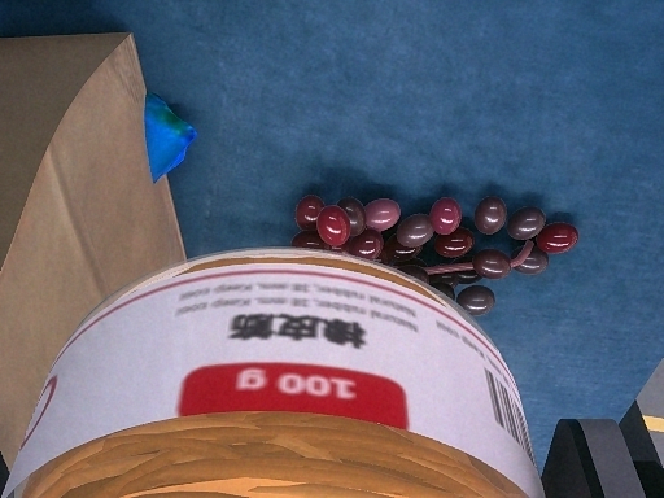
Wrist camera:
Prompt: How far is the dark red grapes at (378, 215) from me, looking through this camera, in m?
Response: Maybe 0.392 meters.

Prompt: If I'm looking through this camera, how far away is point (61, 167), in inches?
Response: It's roughly 10.9 inches from the lens.

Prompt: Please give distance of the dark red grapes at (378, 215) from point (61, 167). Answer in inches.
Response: roughly 6.7 inches

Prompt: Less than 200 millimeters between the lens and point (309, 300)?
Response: Yes.

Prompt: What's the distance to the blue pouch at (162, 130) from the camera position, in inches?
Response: It's roughly 14.4 inches from the lens.

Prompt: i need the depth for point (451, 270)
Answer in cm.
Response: Its depth is about 41.6 centimeters.

